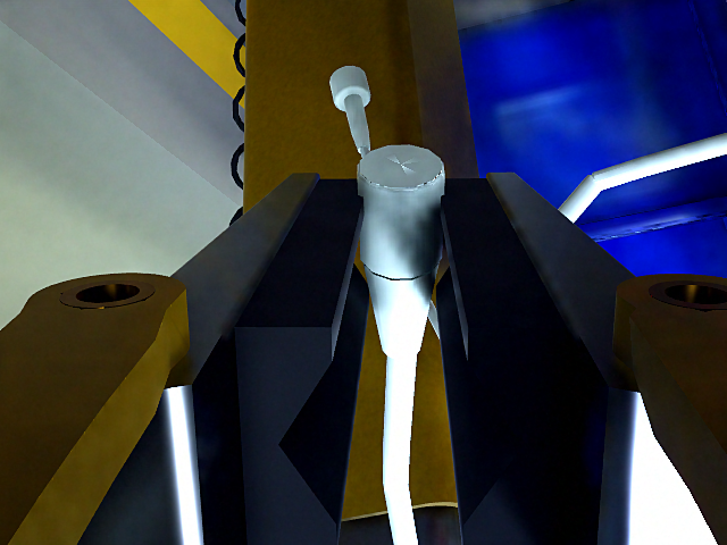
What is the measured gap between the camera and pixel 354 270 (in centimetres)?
13.0

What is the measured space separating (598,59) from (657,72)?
3.08 inches

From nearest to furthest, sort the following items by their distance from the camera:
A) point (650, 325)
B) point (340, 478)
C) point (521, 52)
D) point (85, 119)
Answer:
1. point (650, 325)
2. point (340, 478)
3. point (521, 52)
4. point (85, 119)

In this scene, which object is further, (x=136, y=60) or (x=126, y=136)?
(x=126, y=136)

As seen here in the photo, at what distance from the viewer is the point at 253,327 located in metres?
0.065

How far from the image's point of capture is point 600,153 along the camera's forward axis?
1.041m

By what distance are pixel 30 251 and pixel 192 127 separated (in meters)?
0.524

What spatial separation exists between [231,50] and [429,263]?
3.774ft

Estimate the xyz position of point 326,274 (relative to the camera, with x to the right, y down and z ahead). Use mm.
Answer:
(-3, 0, 79)

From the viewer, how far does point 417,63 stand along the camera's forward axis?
0.670 metres

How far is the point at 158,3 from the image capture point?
3.687 feet

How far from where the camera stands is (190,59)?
1.221 metres

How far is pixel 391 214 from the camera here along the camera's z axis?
11.3 cm

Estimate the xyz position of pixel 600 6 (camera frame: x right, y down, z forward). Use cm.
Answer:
(32.2, -36.3, 114.5)

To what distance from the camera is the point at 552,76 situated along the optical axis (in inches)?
43.90

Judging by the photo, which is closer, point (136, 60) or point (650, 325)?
point (650, 325)

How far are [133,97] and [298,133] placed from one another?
70.2 cm
